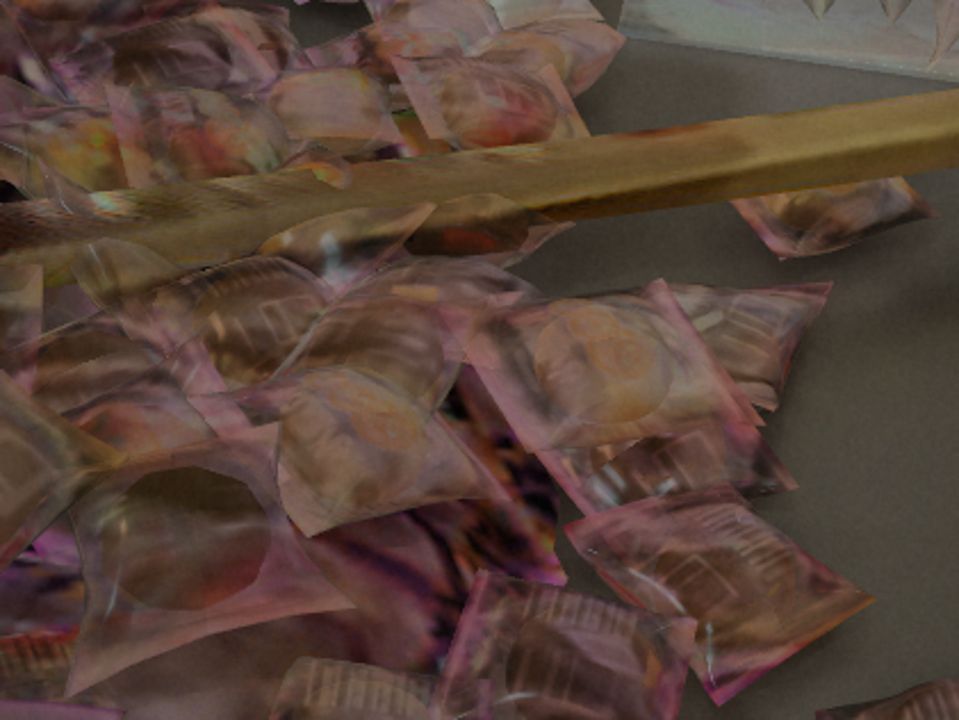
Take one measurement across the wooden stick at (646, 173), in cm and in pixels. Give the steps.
Real size ≈ 3.4 cm
Edge pixels: (641, 130), (651, 211)
Apparent size = √((651 - 641)² + (211 - 130)²) = 82 px
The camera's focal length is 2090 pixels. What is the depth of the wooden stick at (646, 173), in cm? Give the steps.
Depth = focal length · real size / apparent size = 2090 · 3.4 / 82 = 86.7 cm
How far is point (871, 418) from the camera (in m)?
0.851
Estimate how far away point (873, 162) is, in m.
0.887
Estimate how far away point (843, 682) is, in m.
0.751
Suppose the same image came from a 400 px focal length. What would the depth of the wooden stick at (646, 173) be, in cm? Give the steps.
Depth = focal length · real size / apparent size = 400 · 3.4 / 82 = 16.6 cm
